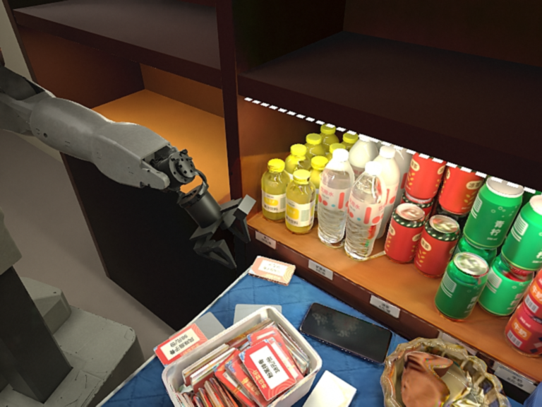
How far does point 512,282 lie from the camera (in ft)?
2.180

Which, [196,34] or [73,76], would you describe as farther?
[73,76]

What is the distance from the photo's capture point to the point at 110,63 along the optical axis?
4.744 ft

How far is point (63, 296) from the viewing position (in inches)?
53.18

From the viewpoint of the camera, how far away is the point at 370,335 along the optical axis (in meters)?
0.738

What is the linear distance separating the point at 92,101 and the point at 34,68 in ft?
0.742

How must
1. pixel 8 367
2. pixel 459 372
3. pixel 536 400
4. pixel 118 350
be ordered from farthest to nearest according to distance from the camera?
pixel 118 350, pixel 8 367, pixel 459 372, pixel 536 400

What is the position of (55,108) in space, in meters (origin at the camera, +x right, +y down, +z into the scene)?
(-0.423, -0.186, 0.763)

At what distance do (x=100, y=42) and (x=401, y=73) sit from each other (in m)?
0.703

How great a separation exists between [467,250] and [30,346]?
43.88 inches

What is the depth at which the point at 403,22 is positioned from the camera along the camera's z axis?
865 millimetres

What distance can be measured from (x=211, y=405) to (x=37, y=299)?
3.046 ft

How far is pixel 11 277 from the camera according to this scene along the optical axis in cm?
95.7

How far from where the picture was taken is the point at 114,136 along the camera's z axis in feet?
2.367

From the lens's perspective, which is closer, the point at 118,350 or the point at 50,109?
the point at 50,109

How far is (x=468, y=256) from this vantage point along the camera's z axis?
686 mm

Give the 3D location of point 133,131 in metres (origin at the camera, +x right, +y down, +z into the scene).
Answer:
(-0.265, -0.137, 0.747)
